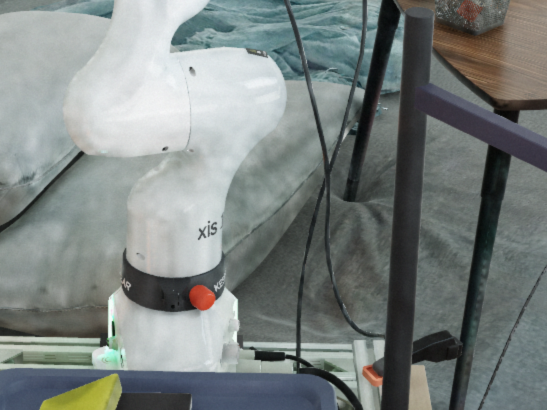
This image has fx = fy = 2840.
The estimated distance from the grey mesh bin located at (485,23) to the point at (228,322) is 0.67 meters.
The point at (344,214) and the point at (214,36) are 0.58 meters apart.
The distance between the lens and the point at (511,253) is 4.21 meters.
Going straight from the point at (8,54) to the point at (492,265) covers 0.77 meters.
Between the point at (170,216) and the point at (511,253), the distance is 1.13 meters.
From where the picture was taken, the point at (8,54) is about 4.12 meters away.
